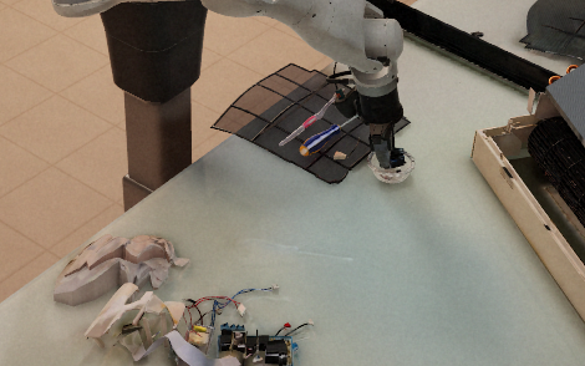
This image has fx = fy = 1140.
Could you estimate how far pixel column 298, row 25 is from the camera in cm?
184

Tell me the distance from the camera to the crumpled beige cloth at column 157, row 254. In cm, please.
195

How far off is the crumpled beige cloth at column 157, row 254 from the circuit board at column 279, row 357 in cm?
32

